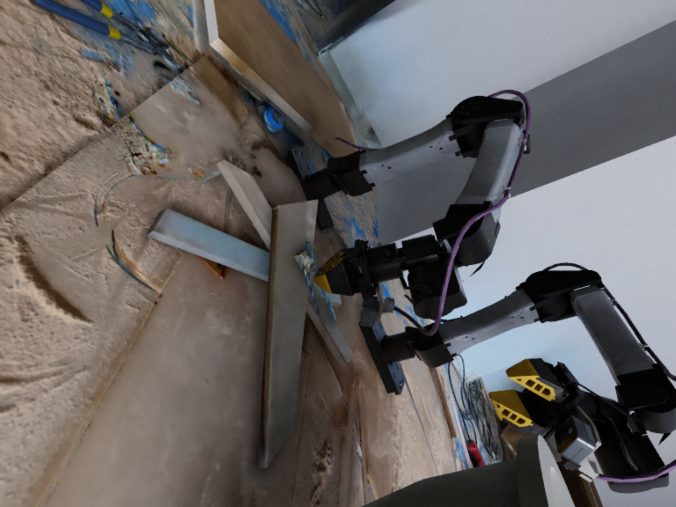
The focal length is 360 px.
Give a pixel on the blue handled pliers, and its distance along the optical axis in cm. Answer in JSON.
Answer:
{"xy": [153, 38], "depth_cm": 55.2}

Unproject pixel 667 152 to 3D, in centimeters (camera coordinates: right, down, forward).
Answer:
(85.6, -26.2, 93.1)

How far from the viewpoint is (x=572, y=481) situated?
1.715 metres

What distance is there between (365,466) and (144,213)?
563 mm

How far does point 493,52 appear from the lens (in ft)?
4.395

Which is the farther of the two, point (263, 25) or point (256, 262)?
point (263, 25)

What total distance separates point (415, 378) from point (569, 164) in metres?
0.759

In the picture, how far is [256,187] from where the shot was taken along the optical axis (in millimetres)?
580

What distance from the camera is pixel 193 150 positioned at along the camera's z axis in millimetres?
531

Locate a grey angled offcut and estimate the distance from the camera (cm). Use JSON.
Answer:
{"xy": [289, 327], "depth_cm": 51.8}

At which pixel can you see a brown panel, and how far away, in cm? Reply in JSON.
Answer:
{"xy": [287, 78], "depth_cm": 85.6}

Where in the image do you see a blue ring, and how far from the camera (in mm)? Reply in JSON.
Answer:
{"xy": [275, 116], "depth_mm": 801}

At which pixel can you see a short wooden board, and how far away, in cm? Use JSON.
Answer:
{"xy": [238, 181], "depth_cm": 54.4}

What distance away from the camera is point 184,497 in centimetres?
34.5

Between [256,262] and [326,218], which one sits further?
[326,218]

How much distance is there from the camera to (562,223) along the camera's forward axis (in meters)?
1.102

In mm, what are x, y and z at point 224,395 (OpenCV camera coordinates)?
(-136, 169, 427)

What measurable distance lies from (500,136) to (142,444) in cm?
62.2

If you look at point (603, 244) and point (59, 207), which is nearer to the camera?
point (59, 207)

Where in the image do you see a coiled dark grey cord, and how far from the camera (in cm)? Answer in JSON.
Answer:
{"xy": [485, 447], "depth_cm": 159.2}

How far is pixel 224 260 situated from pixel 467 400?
4.945 feet

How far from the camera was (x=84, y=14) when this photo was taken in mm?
461

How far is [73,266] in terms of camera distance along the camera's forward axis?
32.8 centimetres
